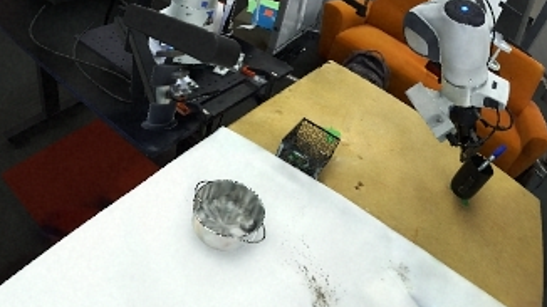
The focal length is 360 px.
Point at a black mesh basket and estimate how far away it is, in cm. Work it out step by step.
Pixel: (292, 140)
Opposite edges: (286, 134), (330, 160)
Size in pixels = √((330 − 286)² + (160 − 134)²) = 51 px
True size ≈ 11.2 cm
Depth = focal length × true size ÷ size in pixels = 360 × 11.2 ÷ 51 = 79.1 cm
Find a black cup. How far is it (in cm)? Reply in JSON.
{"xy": [465, 190], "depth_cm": 78.0}
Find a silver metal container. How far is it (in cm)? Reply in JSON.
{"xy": [220, 223], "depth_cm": 62.2}
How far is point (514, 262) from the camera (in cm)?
71.2
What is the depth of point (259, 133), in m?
0.83
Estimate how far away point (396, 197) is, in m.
0.78
